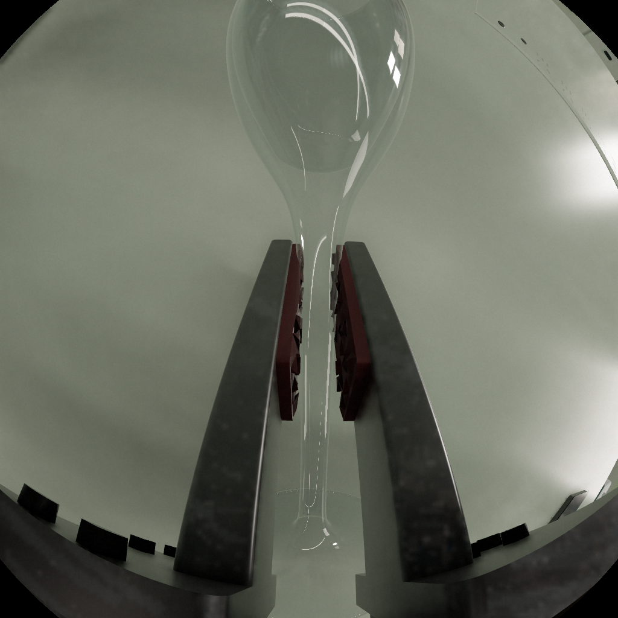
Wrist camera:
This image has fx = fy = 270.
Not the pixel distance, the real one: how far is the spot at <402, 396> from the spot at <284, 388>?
17 millimetres
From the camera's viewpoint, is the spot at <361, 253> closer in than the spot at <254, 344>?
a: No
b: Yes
a
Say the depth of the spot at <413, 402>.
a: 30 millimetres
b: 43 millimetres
a
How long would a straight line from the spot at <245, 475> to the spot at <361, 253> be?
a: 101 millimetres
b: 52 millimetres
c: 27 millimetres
b
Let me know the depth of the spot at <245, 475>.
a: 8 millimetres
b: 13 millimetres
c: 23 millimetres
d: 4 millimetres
c
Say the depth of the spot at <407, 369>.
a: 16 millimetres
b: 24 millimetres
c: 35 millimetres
c
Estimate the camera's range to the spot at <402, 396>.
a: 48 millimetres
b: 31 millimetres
b
